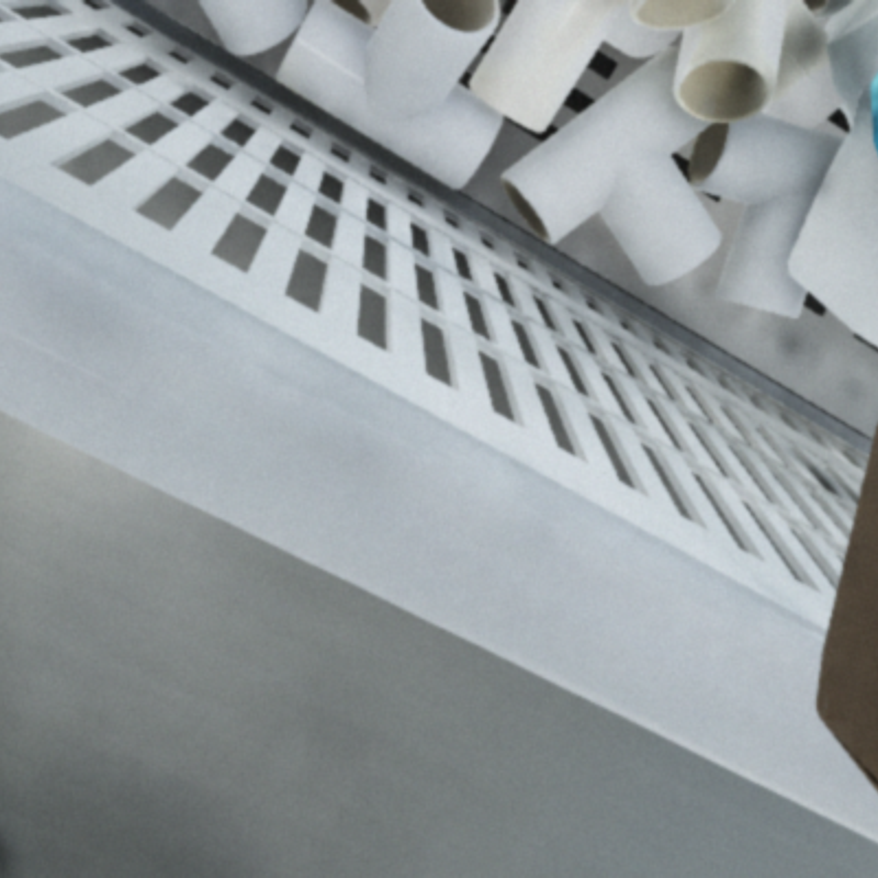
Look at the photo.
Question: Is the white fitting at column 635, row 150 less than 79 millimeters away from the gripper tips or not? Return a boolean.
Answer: False

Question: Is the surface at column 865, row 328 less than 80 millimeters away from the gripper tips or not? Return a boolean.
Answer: False

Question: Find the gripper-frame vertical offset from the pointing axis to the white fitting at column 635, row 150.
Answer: Up 13 millimeters

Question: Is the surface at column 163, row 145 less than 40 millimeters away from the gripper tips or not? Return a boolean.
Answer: False

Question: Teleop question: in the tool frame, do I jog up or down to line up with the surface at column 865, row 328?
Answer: Down

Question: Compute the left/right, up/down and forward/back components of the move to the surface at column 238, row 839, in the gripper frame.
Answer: Left 18 millimeters; down 154 millimeters; forward 149 millimeters

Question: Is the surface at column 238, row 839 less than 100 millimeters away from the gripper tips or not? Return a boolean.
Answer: False

